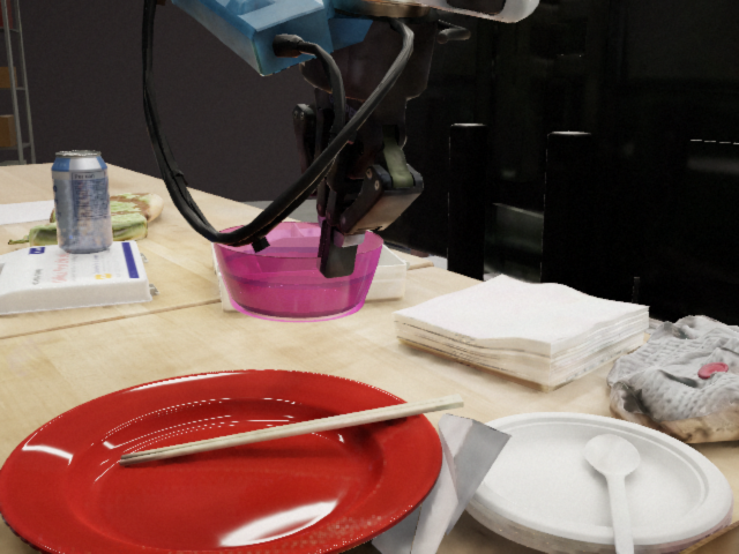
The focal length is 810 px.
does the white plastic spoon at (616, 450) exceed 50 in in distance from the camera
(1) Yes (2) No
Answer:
2
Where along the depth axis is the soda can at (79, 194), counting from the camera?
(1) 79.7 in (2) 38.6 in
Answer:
2
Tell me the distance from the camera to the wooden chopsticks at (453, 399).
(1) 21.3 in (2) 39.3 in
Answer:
1
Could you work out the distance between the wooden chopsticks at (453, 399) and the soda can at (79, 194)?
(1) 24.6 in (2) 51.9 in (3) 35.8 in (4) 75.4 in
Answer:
1
